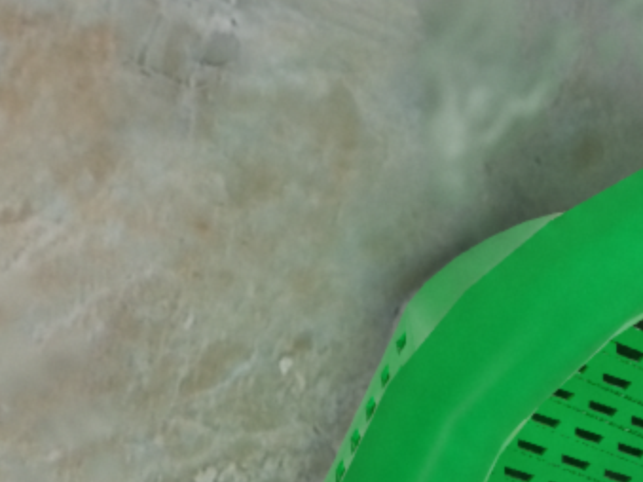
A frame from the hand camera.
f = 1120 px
the spot at pixel (349, 179) depth estimate (centimetres):
22.7
distance from the spot at pixel (152, 334) to the spot at pixel (463, 380) (centimetres):
10.9
lens-to-spot at pixel (183, 10) distance (centimetres):
21.1
z offset the spot at pixel (156, 452) from the spot at pixel (463, 380) (centimetres):
10.4
depth reading for the spot at pixel (152, 334) (centimetres):
22.8
camera-to-spot at pixel (91, 221) distance (centimetres):
21.9
range the spot at pixel (183, 10) to the spot at pixel (55, 319) (centimetres):
6.5
the spot at pixel (55, 319) depth value (centimetres):
22.3
